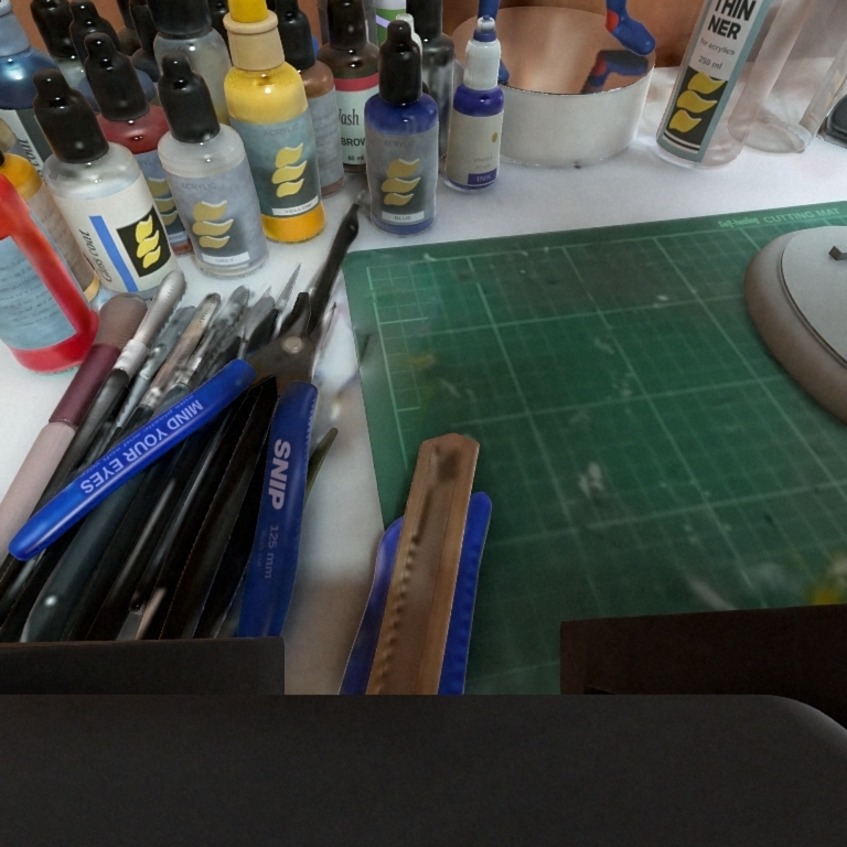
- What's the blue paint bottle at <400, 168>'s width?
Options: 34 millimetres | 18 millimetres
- 34 millimetres
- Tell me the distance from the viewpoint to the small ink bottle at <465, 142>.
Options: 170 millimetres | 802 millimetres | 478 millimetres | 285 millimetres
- 285 millimetres
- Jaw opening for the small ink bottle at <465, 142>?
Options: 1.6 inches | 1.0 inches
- 1.0 inches
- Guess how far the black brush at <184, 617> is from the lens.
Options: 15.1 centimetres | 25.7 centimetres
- 15.1 centimetres
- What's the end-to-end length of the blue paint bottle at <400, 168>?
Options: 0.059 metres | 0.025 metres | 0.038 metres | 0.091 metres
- 0.059 metres
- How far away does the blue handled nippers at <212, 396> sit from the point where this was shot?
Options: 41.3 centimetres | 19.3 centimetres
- 19.3 centimetres
